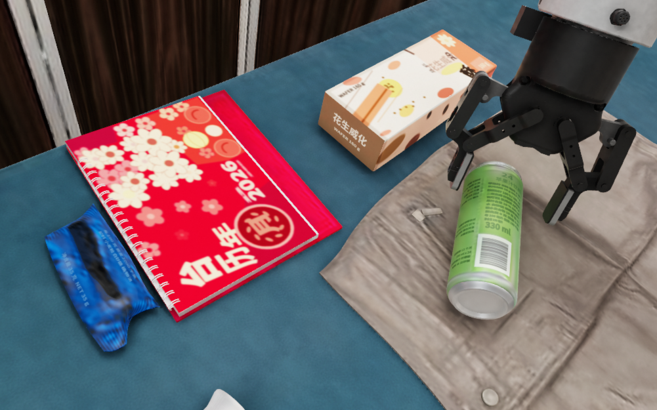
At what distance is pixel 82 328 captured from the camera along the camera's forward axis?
373 millimetres

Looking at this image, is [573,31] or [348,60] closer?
[573,31]

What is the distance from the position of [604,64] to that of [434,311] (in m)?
0.235

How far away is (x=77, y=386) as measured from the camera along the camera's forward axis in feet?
1.141

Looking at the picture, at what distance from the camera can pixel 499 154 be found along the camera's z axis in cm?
57.7

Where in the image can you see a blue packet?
[107, 279]

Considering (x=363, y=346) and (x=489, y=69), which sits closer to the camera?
(x=363, y=346)

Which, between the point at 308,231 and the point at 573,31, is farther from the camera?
the point at 308,231

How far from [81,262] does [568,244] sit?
1.483 feet

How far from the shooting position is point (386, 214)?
1.610 ft

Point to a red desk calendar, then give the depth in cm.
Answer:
[223, 174], 47.3 cm

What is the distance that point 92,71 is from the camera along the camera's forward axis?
3.249 ft

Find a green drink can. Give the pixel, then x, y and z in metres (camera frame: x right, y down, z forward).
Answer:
(485, 187), at (0.146, -0.016, 0.464)

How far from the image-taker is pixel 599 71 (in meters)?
0.370

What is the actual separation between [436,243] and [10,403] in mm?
361

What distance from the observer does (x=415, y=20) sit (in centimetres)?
73.0

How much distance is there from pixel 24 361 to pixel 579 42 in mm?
459

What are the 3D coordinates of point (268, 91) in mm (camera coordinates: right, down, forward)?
(-69, -131, 574)

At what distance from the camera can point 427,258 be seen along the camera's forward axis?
467mm

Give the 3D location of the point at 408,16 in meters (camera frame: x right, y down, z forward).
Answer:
(0.118, -0.278, 0.733)
